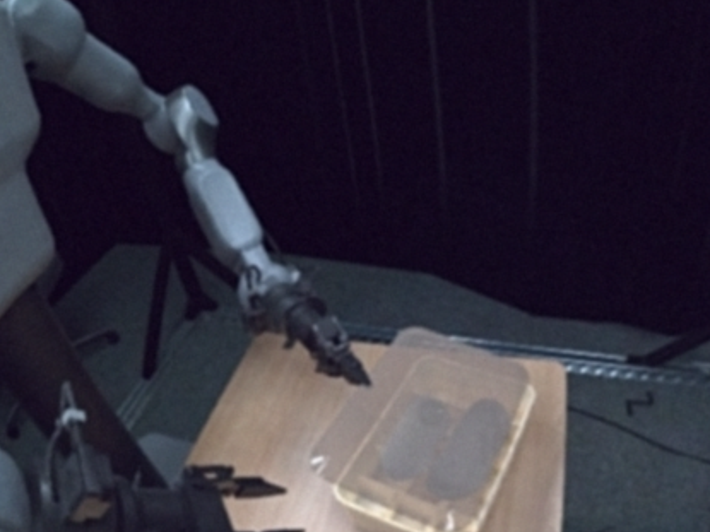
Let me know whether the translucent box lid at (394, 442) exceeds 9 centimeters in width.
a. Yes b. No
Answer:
a
